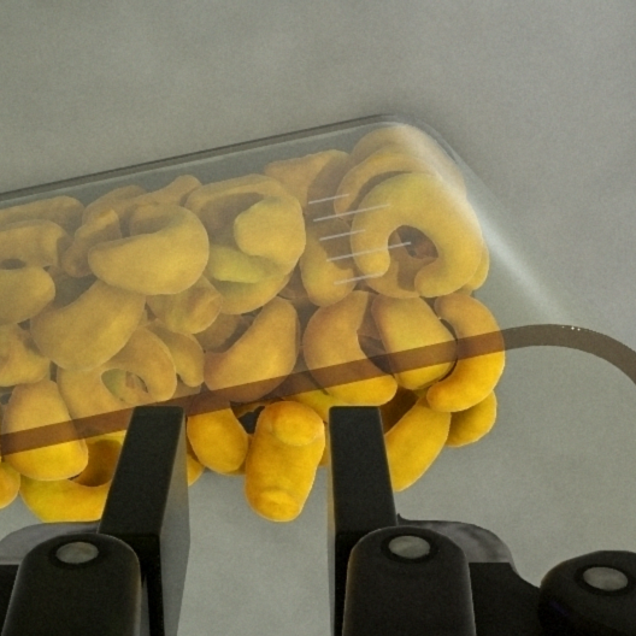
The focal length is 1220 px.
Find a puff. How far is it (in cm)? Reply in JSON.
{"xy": [282, 451], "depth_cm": 32.5}
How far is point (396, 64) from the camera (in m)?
0.317
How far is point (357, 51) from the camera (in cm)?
31.5
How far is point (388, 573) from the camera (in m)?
0.117
